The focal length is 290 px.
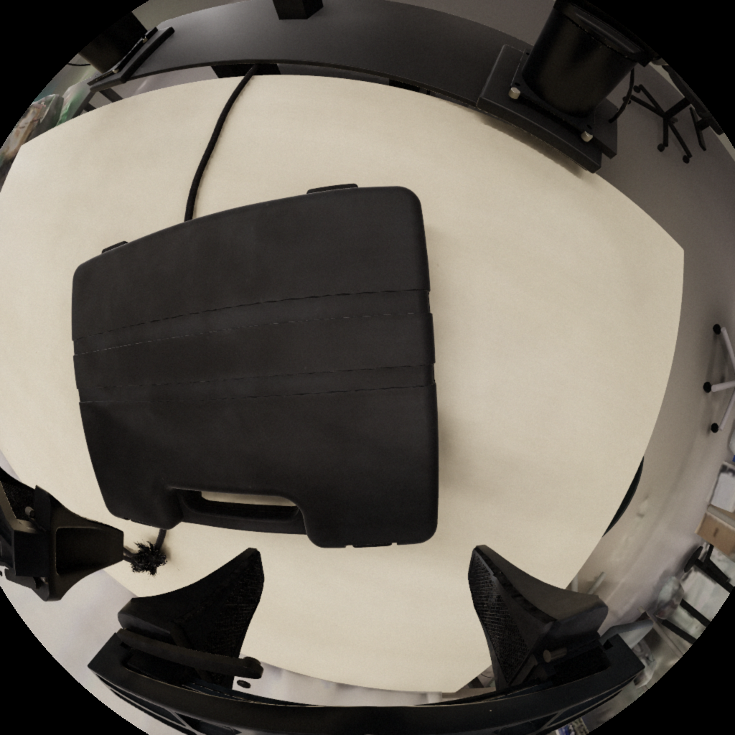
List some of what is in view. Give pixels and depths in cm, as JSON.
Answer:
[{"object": "black cord", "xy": [189, 212], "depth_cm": 19.5}, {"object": "black case", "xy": [256, 311], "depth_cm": 14.5}]

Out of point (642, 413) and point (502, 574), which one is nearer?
point (502, 574)

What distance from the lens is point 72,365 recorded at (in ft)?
0.724

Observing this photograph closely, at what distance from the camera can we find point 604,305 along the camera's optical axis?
194 millimetres

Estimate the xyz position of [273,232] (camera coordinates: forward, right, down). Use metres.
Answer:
(0.139, -0.050, -0.072)

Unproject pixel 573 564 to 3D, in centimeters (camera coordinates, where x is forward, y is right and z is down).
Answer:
(21.7, 22.7, 21.7)

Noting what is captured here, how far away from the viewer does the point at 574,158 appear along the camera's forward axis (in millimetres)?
161

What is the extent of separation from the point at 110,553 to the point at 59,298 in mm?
325

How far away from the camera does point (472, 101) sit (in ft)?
0.551

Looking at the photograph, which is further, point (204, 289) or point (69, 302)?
point (69, 302)

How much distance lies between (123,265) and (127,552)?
342 millimetres

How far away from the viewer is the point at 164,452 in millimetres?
152

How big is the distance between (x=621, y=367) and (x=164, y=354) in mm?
355

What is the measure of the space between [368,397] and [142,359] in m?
0.142

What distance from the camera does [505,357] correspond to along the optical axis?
0.664ft

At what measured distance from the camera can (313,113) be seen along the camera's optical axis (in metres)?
0.190

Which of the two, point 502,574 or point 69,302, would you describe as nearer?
point 502,574

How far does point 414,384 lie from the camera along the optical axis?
0.485 ft
